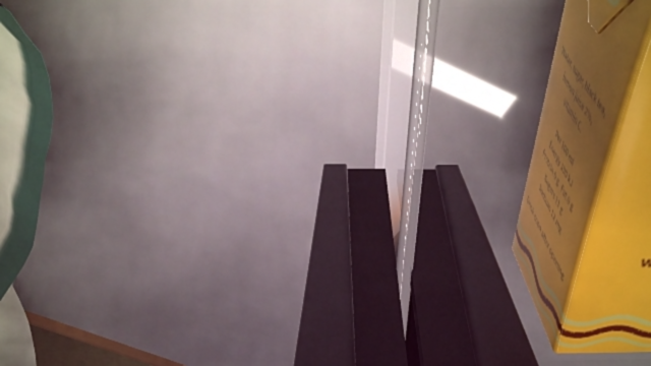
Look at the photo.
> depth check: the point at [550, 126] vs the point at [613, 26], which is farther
Looking at the point at [550, 126] and the point at [613, 26], the one further back is the point at [550, 126].
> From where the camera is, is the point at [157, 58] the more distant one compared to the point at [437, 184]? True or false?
True.
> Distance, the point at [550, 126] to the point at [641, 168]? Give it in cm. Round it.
distance from the point at [550, 126] to the point at [641, 168] is roughly 3 centimetres
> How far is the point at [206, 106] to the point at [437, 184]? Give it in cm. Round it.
A string stretched from the point at [206, 106] to the point at [437, 184] would measure 10 centimetres.
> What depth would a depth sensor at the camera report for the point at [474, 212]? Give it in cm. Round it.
Looking through the camera, the point at [474, 212] is about 13 centimetres away.
